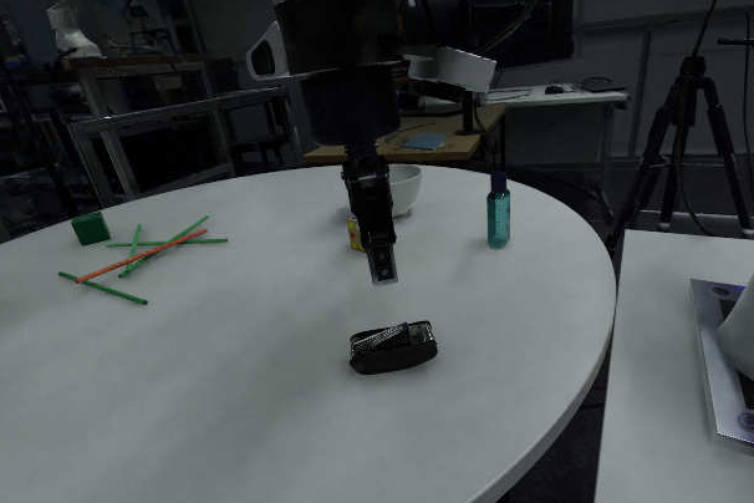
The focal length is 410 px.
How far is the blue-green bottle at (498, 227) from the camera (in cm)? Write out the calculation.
Actual size ≈ 8.6 cm
Edges: (498, 193), (498, 248)
Size in pixels = 248 - 193 = 55 px
Depth = focal length * actual size / size in pixels = 410 * 8.6 / 55 = 64.1 cm
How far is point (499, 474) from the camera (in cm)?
30.6
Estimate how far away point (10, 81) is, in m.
1.02
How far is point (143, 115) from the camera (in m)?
1.74
